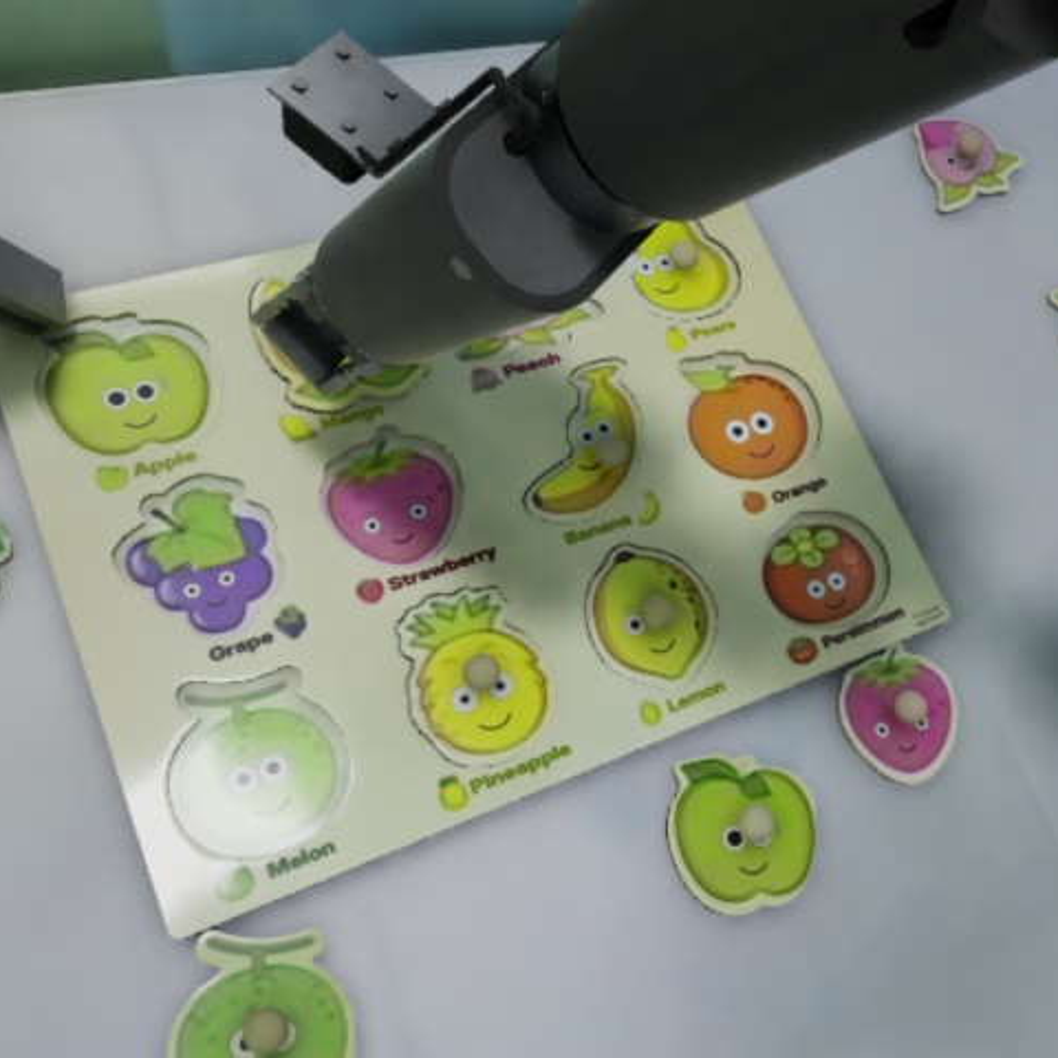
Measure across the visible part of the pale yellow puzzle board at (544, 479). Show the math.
Physical span ≈ 29.6 cm
Opposite edges: (72, 630), (835, 387)
Span in the image = √((835 − 72)² + (630 − 387)²) = 801 px
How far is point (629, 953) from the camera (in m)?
0.378
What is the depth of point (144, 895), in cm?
34.6
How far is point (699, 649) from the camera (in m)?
0.416
